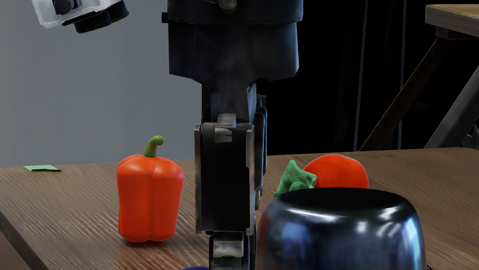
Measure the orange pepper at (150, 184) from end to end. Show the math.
Real size ≈ 6.8 cm
Edges: (149, 140), (152, 240)
Size in the image = √((152 − 149)² + (240 − 140)²) = 100 px
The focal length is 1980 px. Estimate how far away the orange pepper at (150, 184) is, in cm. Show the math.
Depth = focal length × real size / size in the image = 1980 × 6.8 / 100 = 134.6 cm
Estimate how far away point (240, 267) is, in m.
1.085
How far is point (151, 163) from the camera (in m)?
1.334
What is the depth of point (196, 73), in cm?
107.1
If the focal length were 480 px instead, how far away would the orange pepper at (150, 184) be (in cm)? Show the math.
Depth = focal length × real size / size in the image = 480 × 6.8 / 100 = 32.6 cm
